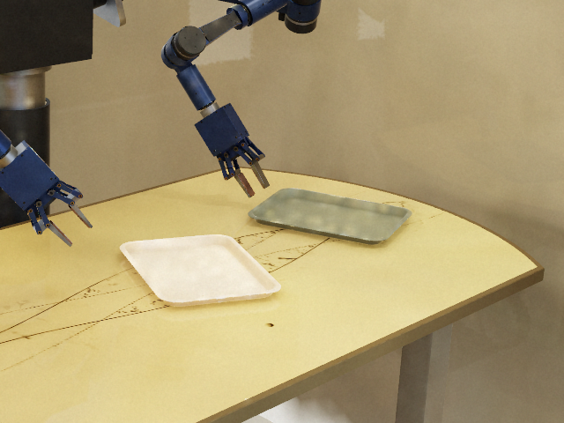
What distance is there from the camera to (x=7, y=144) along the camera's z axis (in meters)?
2.24

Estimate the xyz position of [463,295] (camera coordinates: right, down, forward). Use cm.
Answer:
(33.3, 15.5, 247.5)

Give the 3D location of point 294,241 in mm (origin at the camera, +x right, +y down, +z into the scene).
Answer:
(26, 61, 2692)

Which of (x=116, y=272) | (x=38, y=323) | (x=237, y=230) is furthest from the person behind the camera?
(x=237, y=230)

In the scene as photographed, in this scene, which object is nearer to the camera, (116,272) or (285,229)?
(116,272)

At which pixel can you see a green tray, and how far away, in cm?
[375,229], 278.3 cm

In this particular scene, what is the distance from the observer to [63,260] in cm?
252.5

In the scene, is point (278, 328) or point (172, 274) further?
point (172, 274)

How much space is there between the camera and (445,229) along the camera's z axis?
2.81 m

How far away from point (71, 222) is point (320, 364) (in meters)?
0.77

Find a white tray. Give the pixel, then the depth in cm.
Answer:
[215,258], 257.4 cm

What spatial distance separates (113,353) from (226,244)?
0.53 meters

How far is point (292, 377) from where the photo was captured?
2.11 metres

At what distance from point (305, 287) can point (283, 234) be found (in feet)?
0.91

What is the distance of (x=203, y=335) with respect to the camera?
2.24 meters

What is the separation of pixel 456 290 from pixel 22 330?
801mm

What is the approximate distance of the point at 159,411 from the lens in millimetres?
1982

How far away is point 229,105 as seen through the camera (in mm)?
2845

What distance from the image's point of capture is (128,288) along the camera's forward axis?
7.922 ft
